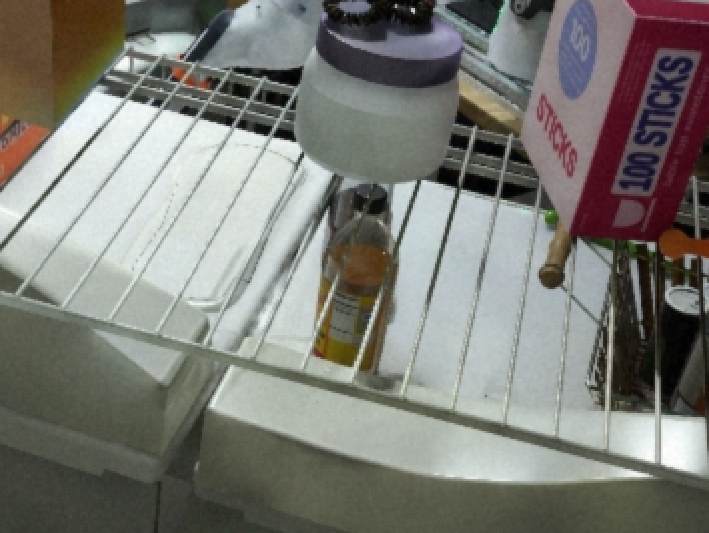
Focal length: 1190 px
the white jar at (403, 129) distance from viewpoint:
713 mm
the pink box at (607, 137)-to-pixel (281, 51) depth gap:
803 mm
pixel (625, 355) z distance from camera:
1106 mm
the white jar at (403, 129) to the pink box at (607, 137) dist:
119 mm
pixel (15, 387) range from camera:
949 mm
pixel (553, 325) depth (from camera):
1188 mm
